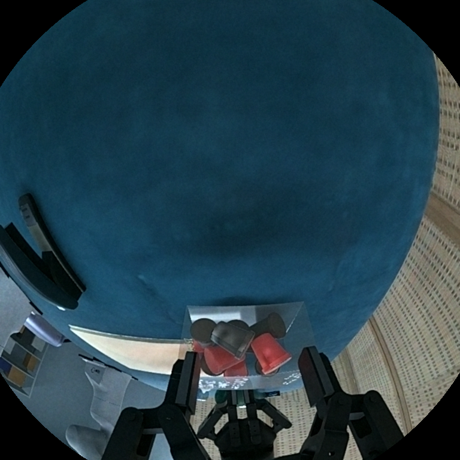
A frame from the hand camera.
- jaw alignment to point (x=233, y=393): left by 1.0 cm, then down by 13.5 cm
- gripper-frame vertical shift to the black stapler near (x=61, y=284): up by 1.9 cm
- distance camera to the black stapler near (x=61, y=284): 12.3 cm
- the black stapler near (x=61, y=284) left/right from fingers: left by 17.8 cm
